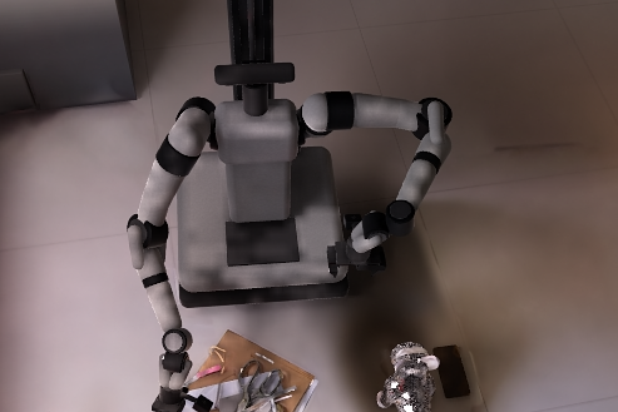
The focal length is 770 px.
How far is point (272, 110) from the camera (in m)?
1.829
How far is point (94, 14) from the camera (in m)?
2.322
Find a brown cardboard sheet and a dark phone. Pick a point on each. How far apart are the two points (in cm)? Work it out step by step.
Brown cardboard sheet: at (238, 352), depth ≈ 218.0 cm
Dark phone: at (458, 382), depth ≈ 216.6 cm
Gap in the image plane ≈ 62.7 cm
Depth gap = 218.0 − 216.6 = 1.4 cm
Straight-line distance = √(gap in the image plane² + depth gap²) = √(62.7² + 1.4²) = 62.7 cm
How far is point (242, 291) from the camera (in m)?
2.175
